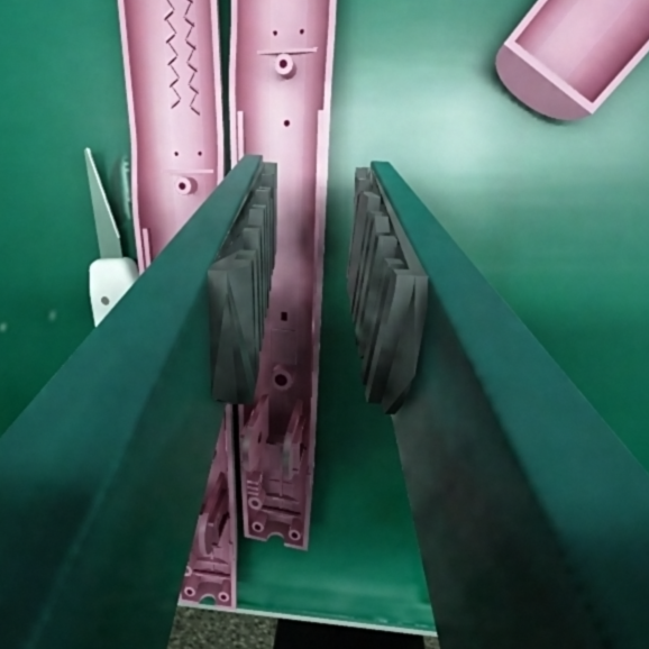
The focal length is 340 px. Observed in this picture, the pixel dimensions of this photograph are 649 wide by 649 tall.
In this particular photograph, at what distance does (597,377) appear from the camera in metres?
0.119

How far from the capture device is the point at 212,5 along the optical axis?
0.069 meters

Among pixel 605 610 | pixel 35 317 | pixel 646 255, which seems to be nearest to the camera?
pixel 605 610

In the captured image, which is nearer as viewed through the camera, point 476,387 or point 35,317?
point 476,387

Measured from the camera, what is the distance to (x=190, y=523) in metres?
0.040

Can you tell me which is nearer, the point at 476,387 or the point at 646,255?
the point at 476,387

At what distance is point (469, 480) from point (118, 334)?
0.099ft

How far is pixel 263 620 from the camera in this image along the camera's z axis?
66.78 inches

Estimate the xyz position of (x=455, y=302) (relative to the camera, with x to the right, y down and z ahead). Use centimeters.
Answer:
(1.3, -0.4, 3.4)

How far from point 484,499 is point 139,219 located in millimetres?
105

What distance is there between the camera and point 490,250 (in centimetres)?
10.3

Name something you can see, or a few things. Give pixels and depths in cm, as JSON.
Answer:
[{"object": "white handled craft knife", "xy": [110, 284], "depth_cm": 10.9}]

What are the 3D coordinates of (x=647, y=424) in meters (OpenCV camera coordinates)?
(0.102, 0.025, 0.125)

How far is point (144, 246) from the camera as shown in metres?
0.099

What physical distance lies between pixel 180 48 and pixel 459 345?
0.112 meters

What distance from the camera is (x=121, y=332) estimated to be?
0.028m

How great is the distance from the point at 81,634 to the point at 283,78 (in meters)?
0.106

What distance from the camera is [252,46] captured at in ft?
0.252
